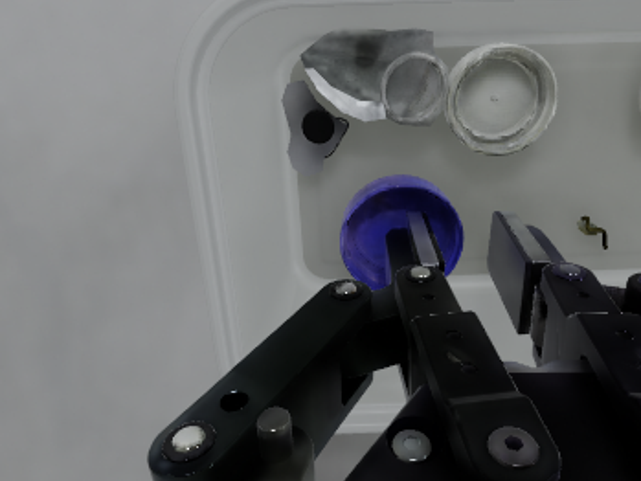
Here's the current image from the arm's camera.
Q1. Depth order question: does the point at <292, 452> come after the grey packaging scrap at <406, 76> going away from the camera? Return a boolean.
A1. false

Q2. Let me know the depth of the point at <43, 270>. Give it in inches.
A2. 7.4 in

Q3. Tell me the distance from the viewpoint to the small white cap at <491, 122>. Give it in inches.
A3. 6.0 in

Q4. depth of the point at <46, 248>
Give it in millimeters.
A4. 183 mm

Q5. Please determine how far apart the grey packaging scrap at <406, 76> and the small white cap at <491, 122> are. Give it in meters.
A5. 0.034 m

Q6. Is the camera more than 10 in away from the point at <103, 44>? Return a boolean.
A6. false

